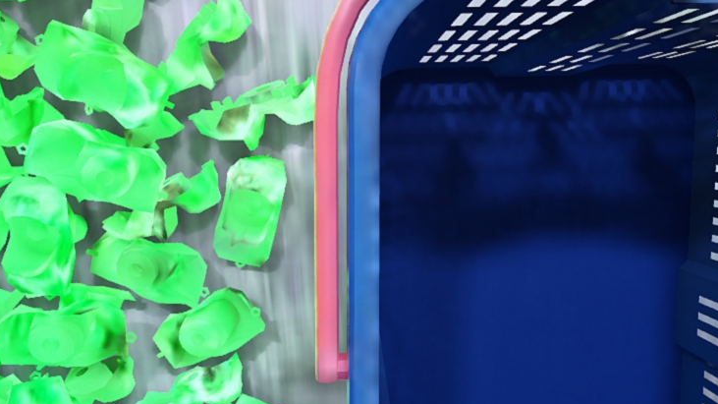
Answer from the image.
In the real scene, pixel [376, 95] and the blue basket seen at [461, 174] are separated by 15.6 cm, point to point.
The estimated depth of the blue basket seen at [461, 174] from the camera is 29.6 cm.
For pixel [376, 95] versus pixel [10, 131], closer to the camera is pixel [376, 95].
